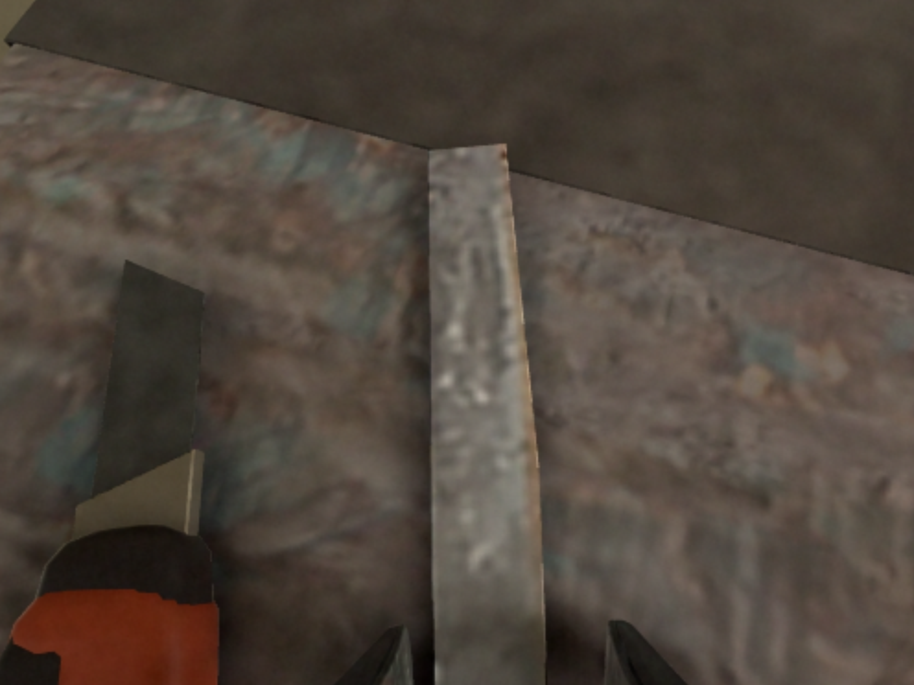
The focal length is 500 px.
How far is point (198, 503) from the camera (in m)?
0.10
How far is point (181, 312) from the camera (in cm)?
10.8
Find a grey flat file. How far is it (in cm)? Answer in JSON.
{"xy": [494, 680], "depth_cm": 9.3}
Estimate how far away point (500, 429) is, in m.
0.11
